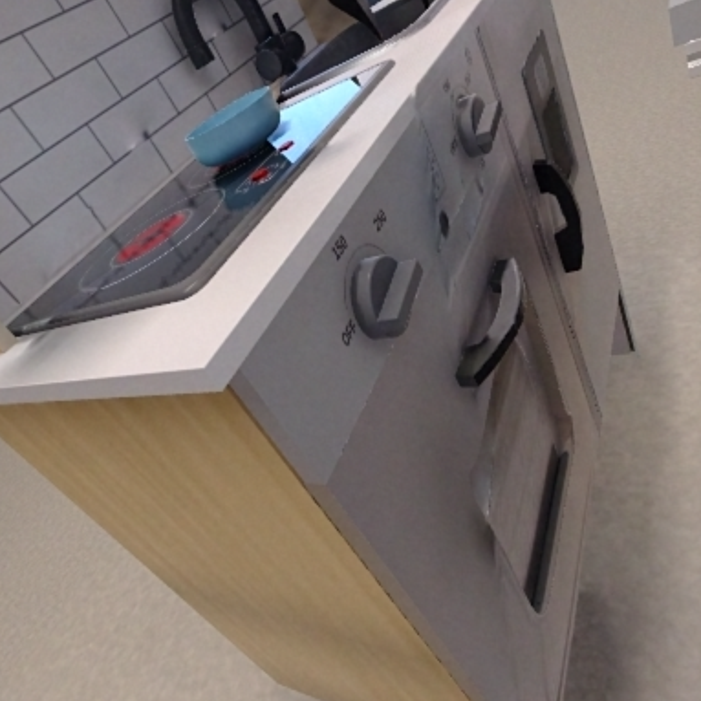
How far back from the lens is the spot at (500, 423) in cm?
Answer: 43.7
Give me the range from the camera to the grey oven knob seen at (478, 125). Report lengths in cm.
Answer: 38.4
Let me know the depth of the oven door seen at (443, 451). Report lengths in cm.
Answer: 32.6
